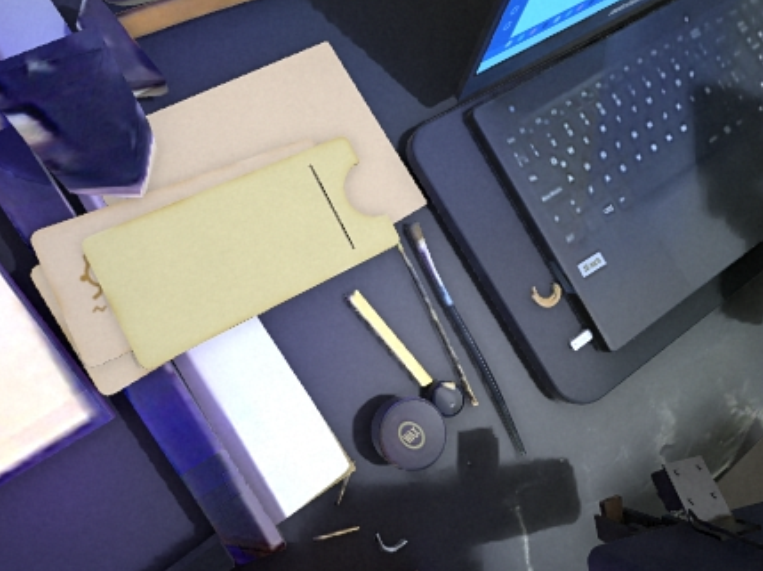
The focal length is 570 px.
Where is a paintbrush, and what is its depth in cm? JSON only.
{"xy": [443, 294], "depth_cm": 46.1}
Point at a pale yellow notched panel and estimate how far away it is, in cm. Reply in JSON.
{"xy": [168, 253], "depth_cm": 39.2}
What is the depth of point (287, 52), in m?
0.472
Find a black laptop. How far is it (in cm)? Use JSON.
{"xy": [642, 132], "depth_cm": 50.1}
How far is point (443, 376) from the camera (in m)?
0.459
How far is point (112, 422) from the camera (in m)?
0.400
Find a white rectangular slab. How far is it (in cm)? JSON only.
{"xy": [290, 443], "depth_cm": 40.5}
